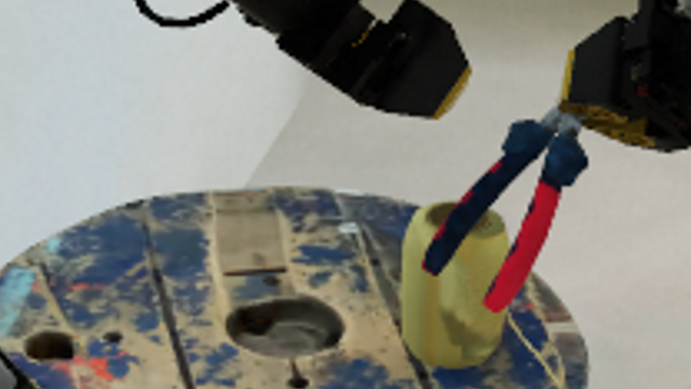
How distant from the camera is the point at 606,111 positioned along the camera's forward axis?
136.3cm

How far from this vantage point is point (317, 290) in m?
1.767

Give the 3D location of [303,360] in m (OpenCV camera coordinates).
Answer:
(-0.029, 0.118, 1.678)

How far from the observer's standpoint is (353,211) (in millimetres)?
1883

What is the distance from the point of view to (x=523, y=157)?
1424 mm

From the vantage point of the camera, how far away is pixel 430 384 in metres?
1.655

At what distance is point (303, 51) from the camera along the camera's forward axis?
4.104 ft

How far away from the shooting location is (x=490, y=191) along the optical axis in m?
1.431

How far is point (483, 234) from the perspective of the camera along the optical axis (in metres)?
1.634

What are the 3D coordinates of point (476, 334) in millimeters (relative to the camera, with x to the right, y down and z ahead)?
(93, 99, 1657)

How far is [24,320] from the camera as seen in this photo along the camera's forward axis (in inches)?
67.53

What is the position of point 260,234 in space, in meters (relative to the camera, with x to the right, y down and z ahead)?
(-0.066, 0.031, 1.843)

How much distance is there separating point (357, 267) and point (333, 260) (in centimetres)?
2.0
